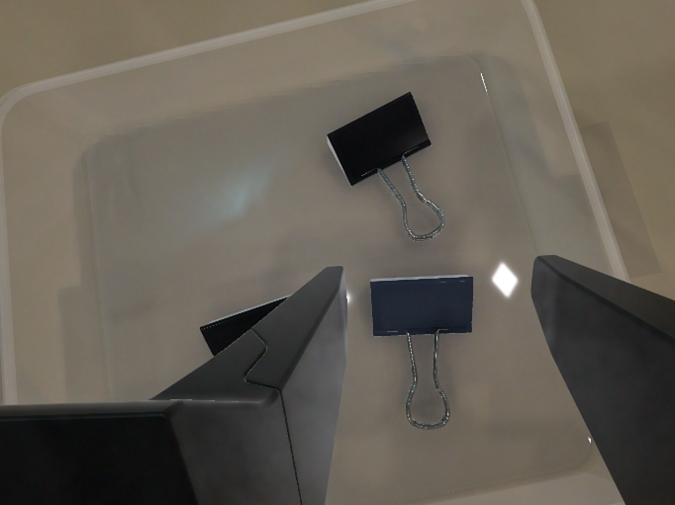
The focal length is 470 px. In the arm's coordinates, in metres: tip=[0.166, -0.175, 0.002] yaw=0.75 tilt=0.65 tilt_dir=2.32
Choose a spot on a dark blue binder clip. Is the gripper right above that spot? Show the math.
Dark blue binder clip: at (415, 301)
Spot straight below the gripper: (422, 299)
Offset right in the image ≈ -0.002 m
Offset up in the image ≈ -0.001 m
Image right, in the arm's axes = (cos(yaw), sin(yaw)) = (cos(0.75), sin(0.75)) = (0.732, 0.682)
Image up, in the arm's axes = (-sin(yaw), cos(yaw)) = (-0.682, 0.732)
Move = offset right × image right + offset up × image up = -0.002 × (0.732, 0.682) + (-0.001) × (-0.682, 0.732) = (-0.001, -0.002) m
Target = tip + move = (0.166, -0.175) + (-0.001, -0.002) = (0.165, -0.177) m
Distance to move = √((-0.001)² + (-0.002)²) = 0.002 m
Lined up (within 0.02 m)? 0.002 < 0.02, so yes
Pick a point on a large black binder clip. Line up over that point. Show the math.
Large black binder clip: at (393, 141)
Spot straight below the gripper: (422, 299)
Offset right in the image ≈ -0.006 m
Offset up in the image ≈ 0.055 m
Image right, in the arm's axes = (cos(yaw), sin(yaw)) = (cos(0.75), sin(0.75)) = (0.732, 0.682)
Image up, in the arm's axes = (-sin(yaw), cos(yaw)) = (-0.682, 0.732)
Move = offset right × image right + offset up × image up = -0.006 × (0.732, 0.682) + 0.055 × (-0.682, 0.732) = (-0.042, 0.036) m
Target = tip + move = (0.166, -0.175) + (-0.042, 0.036) = (0.124, -0.139) m
Distance to move = √((-0.042)² + 0.036²) = 0.055 m
Already lined up (within 0.02 m)? 0.055 ≥ 0.02, so no
